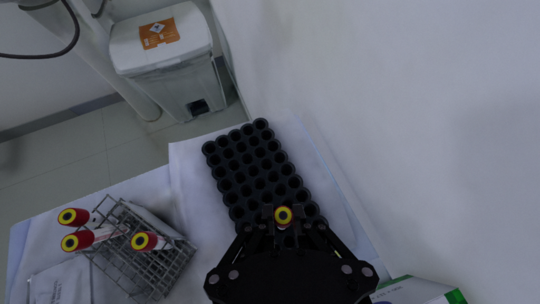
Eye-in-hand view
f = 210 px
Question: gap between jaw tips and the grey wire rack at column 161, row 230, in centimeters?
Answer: About 13.1cm.

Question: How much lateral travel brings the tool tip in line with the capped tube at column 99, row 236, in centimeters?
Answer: Just about 17.2cm to the left.

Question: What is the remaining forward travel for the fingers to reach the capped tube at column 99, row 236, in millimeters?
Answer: 9mm forward.

